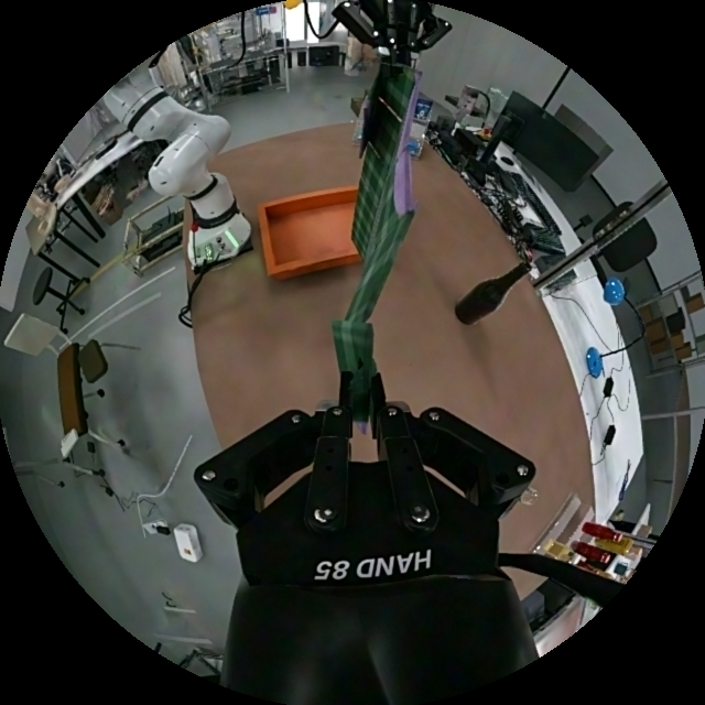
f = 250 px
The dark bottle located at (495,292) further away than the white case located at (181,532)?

No.

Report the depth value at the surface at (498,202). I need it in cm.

Approximately 85.3 centimetres.

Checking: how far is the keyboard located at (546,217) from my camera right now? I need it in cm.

About 85.8 centimetres from the camera.

